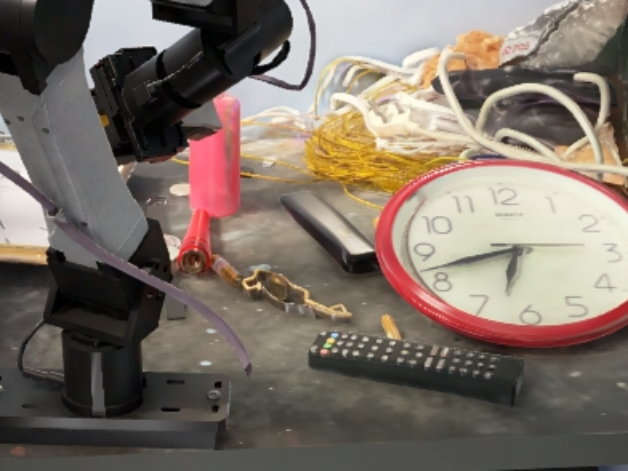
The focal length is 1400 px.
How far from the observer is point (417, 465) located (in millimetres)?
1131

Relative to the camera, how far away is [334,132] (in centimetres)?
159.3

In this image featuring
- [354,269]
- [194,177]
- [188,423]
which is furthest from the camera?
[194,177]

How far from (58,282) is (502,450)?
1.246 feet

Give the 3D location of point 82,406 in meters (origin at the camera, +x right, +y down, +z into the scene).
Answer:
(-0.181, 0.133, 1.086)

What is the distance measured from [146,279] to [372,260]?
1.242ft

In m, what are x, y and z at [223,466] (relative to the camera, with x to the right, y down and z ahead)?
(-0.072, 0.184, 1.110)

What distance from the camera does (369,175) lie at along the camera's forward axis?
5.031ft

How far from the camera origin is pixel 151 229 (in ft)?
3.478

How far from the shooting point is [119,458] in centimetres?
109.5

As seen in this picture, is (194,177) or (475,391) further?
(194,177)

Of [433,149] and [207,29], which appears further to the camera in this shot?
[433,149]

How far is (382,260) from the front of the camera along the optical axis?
51.39 inches

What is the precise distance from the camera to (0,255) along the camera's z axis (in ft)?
4.276

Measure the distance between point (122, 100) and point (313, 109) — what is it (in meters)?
0.465

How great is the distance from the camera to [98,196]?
1.001 metres

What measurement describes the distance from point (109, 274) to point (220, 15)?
23.0cm
